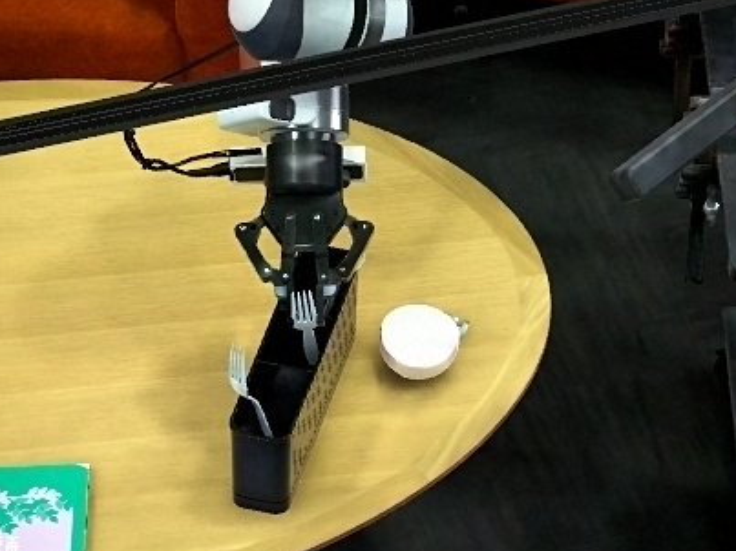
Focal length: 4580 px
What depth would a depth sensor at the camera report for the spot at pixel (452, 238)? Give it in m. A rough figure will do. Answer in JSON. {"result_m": 4.7}
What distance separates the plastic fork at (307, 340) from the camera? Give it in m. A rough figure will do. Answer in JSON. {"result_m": 4.4}
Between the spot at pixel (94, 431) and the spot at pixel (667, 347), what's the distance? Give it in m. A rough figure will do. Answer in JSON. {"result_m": 1.0}
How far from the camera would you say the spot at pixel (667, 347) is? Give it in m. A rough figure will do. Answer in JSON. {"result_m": 5.3}
